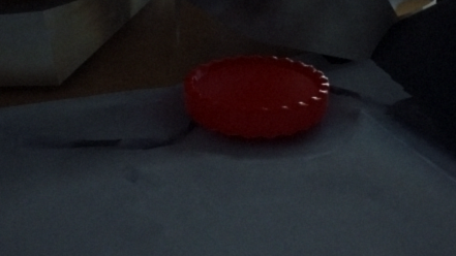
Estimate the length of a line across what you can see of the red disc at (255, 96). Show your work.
Actual size ≈ 2.9 cm
Edge pixels: (185, 96), (328, 96)
Apparent size = 328 - 185 = 143 px
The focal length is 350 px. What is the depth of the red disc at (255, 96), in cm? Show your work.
Distance from the camera = focal length · actual size / apparent size = 350 · 2.9 / 143 = 7.1 cm
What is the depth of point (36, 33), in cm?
8.3
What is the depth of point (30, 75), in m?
0.09
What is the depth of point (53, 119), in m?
0.07
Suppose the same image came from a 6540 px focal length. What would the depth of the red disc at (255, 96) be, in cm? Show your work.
Distance from the camera = focal length · actual size / apparent size = 6540 · 2.9 / 143 = 132.6 cm
